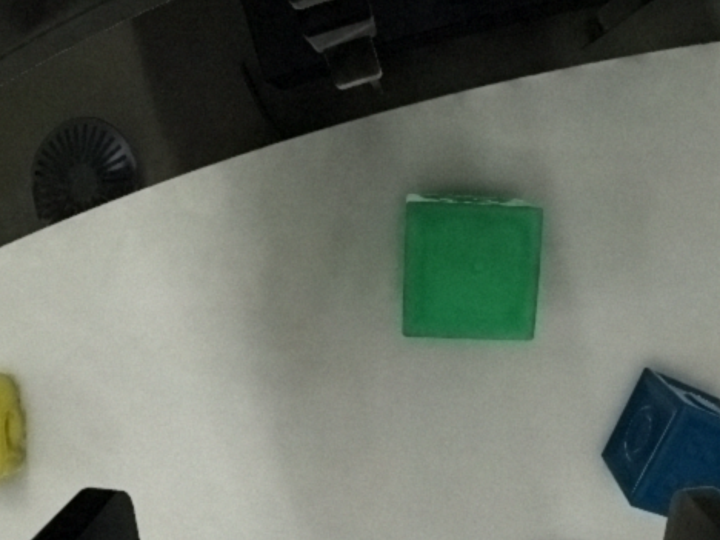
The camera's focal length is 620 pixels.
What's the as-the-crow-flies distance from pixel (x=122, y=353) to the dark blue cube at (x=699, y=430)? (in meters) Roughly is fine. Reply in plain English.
The real-world distance between pixel (x=122, y=353) and the dark blue cube at (x=699, y=430) is approximately 0.29m.
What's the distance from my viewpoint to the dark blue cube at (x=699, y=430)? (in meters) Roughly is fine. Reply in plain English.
Seen from the camera, the dark blue cube at (x=699, y=430) lies at a depth of 0.24m.
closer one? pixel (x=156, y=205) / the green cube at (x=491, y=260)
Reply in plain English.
The nearer to the camera, of pixel (x=156, y=205) and the green cube at (x=491, y=260), is the green cube at (x=491, y=260).
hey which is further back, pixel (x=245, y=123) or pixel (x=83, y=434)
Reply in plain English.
Between pixel (x=83, y=434) and pixel (x=245, y=123), the one that lies farther from the camera is pixel (x=245, y=123).
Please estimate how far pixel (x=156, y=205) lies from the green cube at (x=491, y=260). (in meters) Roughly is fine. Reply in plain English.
The vector from pixel (x=156, y=205) to the green cube at (x=491, y=260) has a length of 0.17m.
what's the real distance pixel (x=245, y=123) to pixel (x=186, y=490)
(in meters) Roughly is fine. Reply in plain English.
Pixel (x=245, y=123) and pixel (x=186, y=490) are 0.67m apart.
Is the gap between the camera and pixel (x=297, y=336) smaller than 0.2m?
nope
